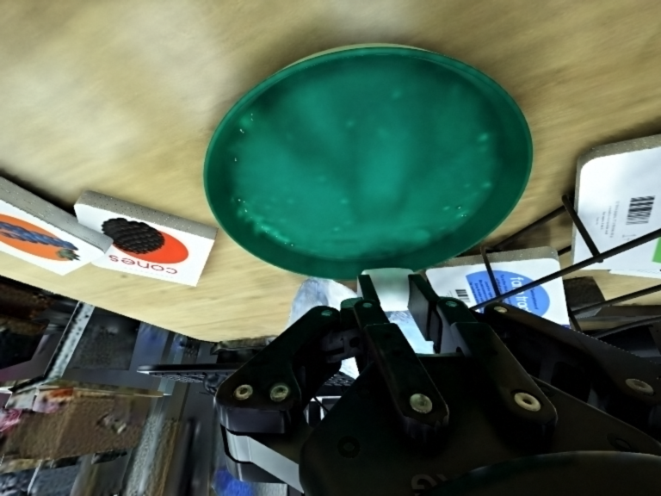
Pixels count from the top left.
Q1. Could you figure out which of the keyboard at [185, 373] and the black wire rack at [566, 199] is farther away?
A1. the keyboard

Q2. What is the Euclidean distance between the keyboard at [185, 373] and the green plate at [281, 175]? I need it in m. No need to be exact.
A2. 0.51 metres

Q3. The spot at [193, 257] is it farther from camera than the green plate at [281, 175]?
A3. yes

Q4. Judge whether the spot at [608, 201] lies more than 0.086 metres away from the camera.
A4. yes

Q5. Between the spot at [21, 221] and the spot at [645, 60], which is further from where the shot was taken?
A5. the spot at [21, 221]

Q6. What's the camera depth reading for the spot at [349, 160]? I need it in m. No need to be exact.
A6. 0.16 metres

